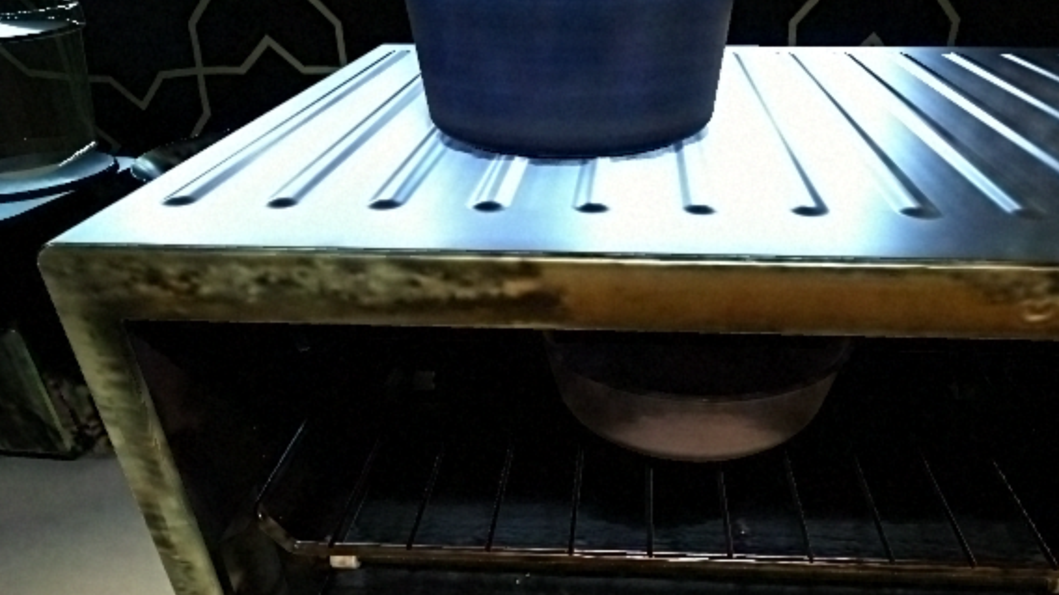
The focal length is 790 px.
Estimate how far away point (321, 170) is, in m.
0.237
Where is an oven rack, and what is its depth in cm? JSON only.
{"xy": [679, 560], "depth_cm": 24.8}
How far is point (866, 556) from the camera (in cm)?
36.4
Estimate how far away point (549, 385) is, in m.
0.464
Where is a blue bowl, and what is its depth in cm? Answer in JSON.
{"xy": [495, 83], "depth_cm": 23.0}
